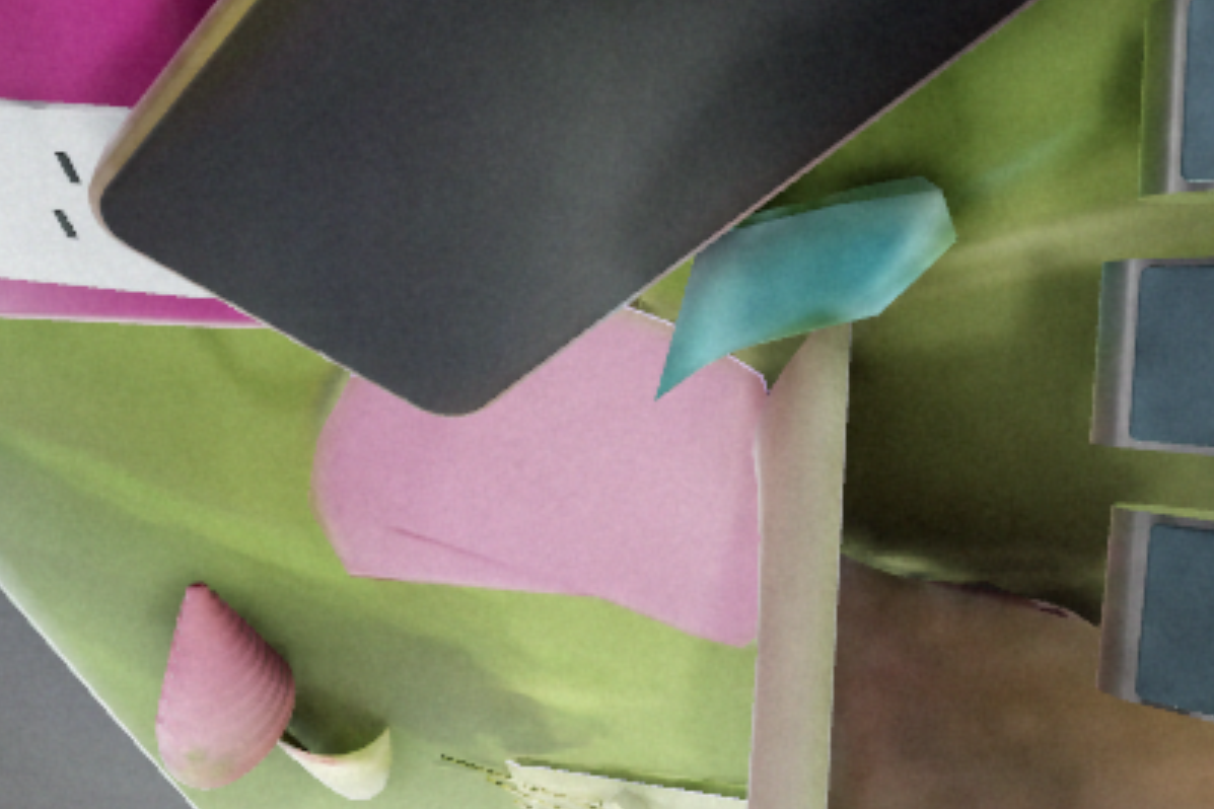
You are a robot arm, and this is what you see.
| gripper opening for the pink ridged cone near (199, 734) | 0.04 metres |
